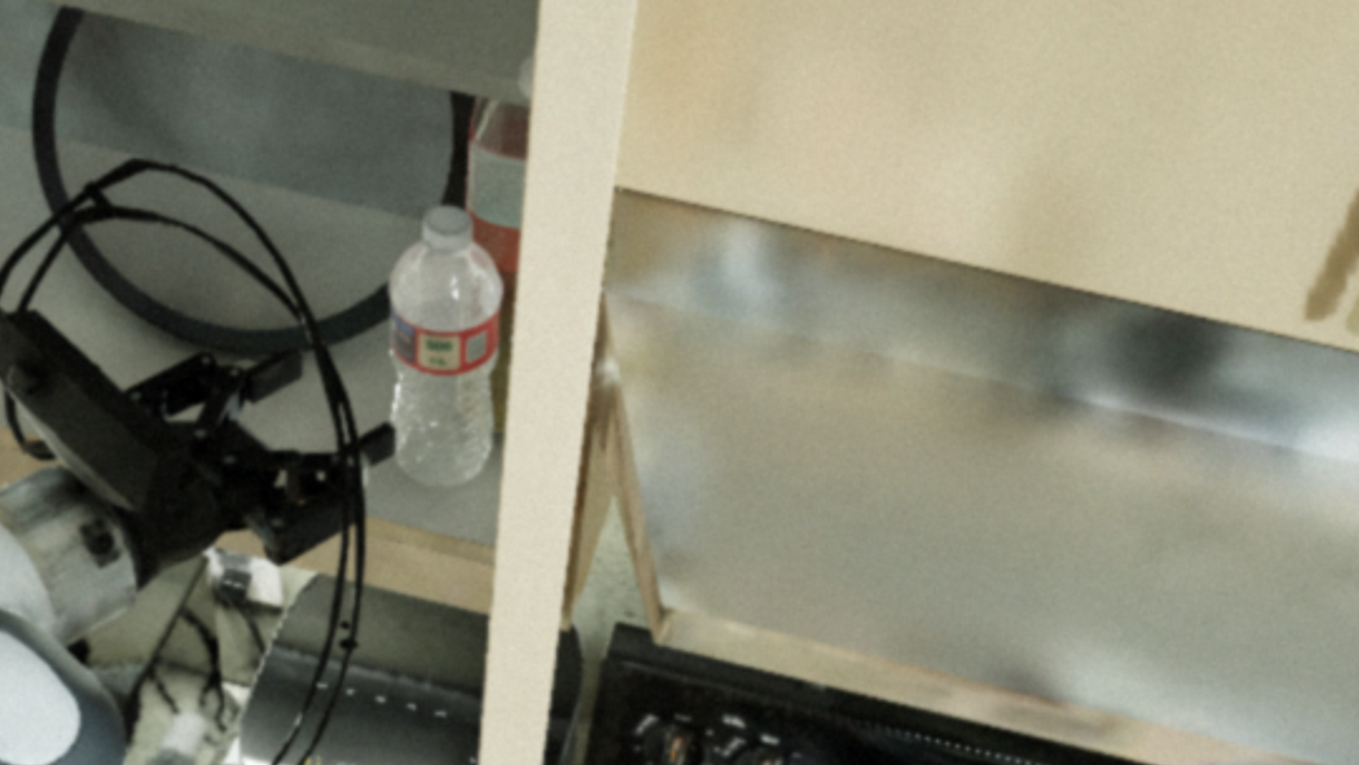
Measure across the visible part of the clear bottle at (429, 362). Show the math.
Real span ≈ 6.1 cm
Edge pixels: (392, 362), (495, 362)
Span in the image = 495 - 392 = 103 px
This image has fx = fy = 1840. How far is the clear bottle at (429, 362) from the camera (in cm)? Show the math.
Distance = focal length · real span / span in the image = 1840 · 6.1 / 103 = 109.0 cm
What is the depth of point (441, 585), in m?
1.16
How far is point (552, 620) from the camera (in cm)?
49.9
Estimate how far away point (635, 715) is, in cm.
148.0
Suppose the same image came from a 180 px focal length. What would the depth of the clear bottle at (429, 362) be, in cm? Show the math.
Distance = focal length · real span / span in the image = 180 · 6.1 / 103 = 10.7 cm
